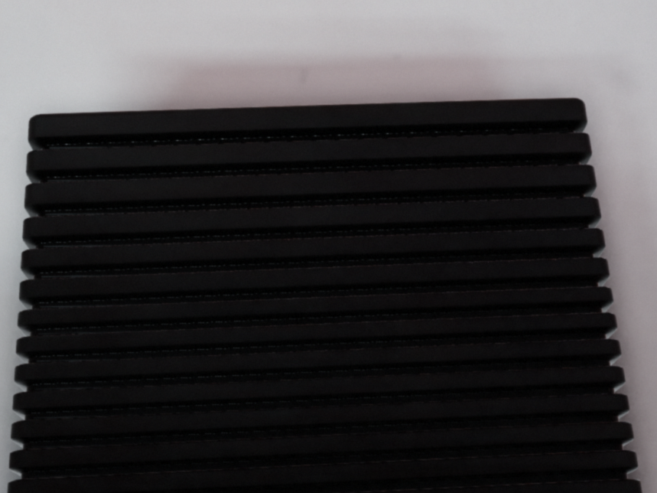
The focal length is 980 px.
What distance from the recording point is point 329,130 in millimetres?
115

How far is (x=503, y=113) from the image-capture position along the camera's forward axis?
11.6cm

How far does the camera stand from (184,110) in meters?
0.115

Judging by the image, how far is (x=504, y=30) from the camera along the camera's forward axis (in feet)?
0.500

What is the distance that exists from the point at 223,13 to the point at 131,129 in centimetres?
4.5

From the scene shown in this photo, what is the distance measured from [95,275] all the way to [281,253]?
0.021 m

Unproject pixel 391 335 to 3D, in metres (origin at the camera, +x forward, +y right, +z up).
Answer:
(0.107, 0.007, -0.010)

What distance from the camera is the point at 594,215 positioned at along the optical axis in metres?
0.112

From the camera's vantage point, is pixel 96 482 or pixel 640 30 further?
pixel 640 30

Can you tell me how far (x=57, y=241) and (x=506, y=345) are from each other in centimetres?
5.2

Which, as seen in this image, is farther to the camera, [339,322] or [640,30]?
[640,30]

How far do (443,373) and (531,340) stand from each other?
11 mm

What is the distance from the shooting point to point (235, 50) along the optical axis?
0.493 ft

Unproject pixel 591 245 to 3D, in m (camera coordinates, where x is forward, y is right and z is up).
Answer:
(0.111, 0.030, 0.000)

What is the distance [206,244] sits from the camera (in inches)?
4.32

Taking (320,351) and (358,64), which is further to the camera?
(358,64)

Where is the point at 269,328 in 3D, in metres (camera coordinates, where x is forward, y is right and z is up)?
(0.107, -0.006, -0.009)

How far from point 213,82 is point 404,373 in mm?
63

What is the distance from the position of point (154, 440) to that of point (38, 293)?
21mm

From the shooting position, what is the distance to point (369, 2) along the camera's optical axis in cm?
15.4

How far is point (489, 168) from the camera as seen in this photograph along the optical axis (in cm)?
11.4
